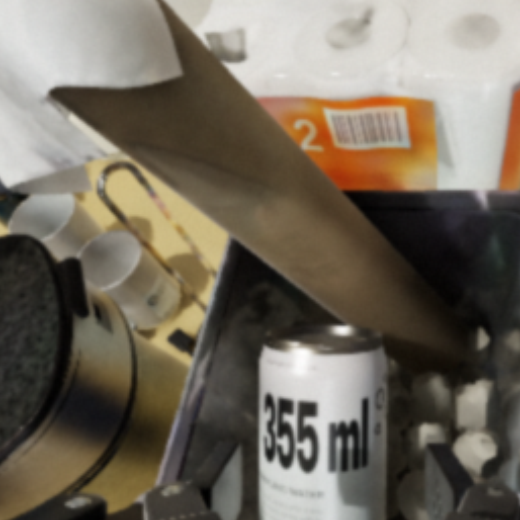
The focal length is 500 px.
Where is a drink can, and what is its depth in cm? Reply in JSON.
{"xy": [338, 484], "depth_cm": 20.1}
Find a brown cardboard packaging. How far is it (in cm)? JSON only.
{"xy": [154, 85], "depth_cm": 14.7}
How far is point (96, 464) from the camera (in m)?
0.298
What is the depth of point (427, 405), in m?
0.259
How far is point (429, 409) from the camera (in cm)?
26.0
